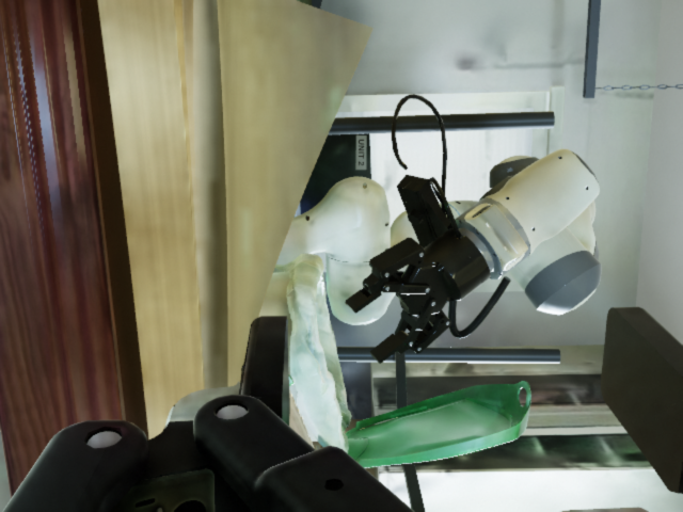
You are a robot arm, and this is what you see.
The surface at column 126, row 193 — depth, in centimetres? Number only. 24.8
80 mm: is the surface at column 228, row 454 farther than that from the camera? Yes.
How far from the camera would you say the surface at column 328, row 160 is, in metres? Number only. 1.610
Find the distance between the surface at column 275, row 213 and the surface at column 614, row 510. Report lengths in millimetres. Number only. 179
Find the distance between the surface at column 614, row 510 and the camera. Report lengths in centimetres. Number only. 10.2
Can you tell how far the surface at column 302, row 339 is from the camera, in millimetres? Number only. 726
